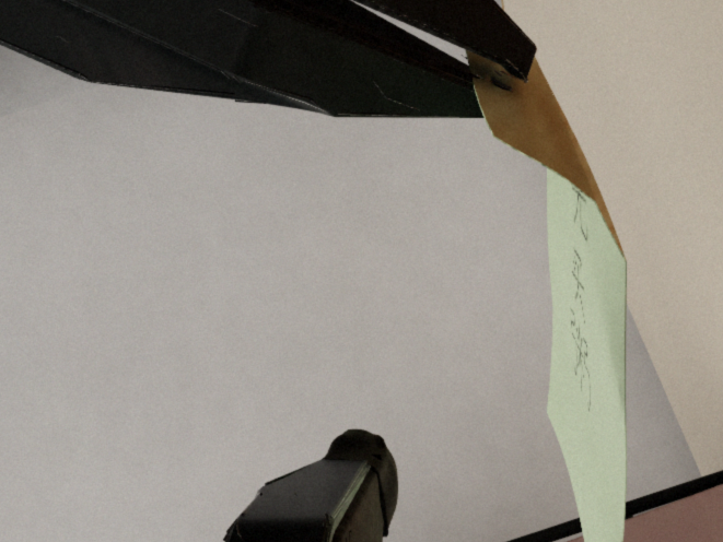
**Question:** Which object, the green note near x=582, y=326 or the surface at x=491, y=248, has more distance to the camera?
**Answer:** surface at x=491, y=248

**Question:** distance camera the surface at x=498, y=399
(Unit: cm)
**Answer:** 70.3

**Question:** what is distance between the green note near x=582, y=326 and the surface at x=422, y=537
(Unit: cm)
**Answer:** 55.8

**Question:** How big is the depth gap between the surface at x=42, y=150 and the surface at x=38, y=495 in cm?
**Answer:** 14.4

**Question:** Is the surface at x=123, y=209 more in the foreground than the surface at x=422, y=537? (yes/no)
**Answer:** no

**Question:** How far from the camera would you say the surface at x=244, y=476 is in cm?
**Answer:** 71.4

